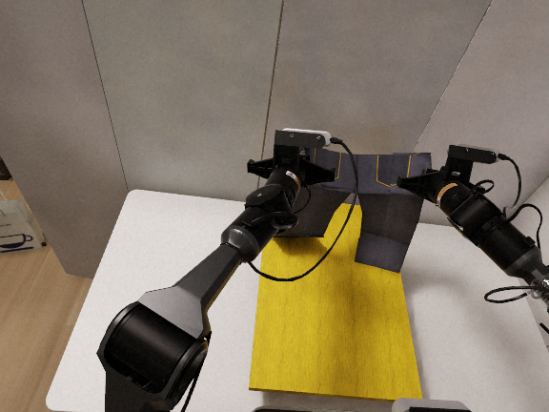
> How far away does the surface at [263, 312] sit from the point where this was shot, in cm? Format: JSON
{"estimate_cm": 86.0}
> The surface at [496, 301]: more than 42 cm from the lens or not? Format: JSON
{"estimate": true}
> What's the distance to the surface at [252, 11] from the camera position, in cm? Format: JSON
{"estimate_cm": 75.2}
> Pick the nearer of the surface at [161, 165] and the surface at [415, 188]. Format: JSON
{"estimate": "surface at [415, 188]"}
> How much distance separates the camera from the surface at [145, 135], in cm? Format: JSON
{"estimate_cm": 101.8}
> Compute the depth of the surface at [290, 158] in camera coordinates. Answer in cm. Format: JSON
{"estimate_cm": 64.5}
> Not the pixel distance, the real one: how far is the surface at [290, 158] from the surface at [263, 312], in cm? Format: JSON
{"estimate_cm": 38.7}
